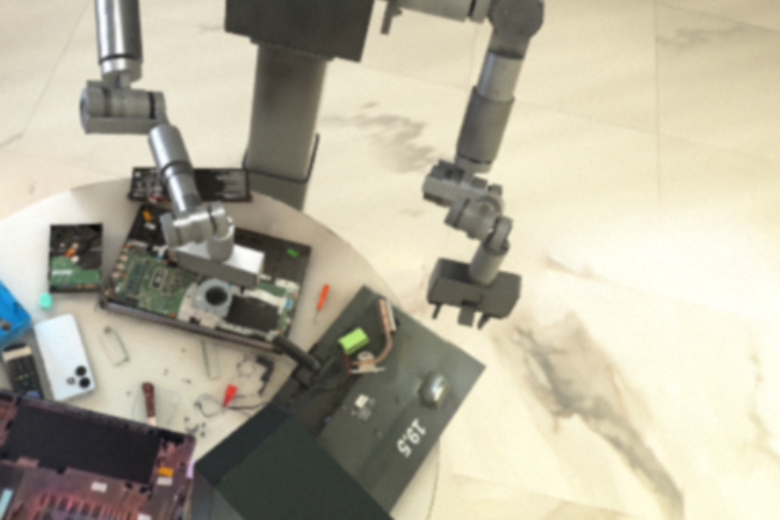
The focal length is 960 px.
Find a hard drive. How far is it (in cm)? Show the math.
Position in the image: (72, 251)
Edge pixels: (49, 258), (102, 258)
Apparent size = 102 - 49 = 53 px
Actual size ≈ 10.1 cm
Depth = focal length * actual size / apparent size = 960 * 10.1 / 53 = 182.9 cm
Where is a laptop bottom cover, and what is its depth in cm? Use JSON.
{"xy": [43, 507], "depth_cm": 150.6}
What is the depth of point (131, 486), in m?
1.536
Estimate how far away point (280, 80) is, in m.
1.964
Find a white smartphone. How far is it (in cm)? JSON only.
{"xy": [61, 331], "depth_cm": 180.0}
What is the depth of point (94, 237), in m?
1.911
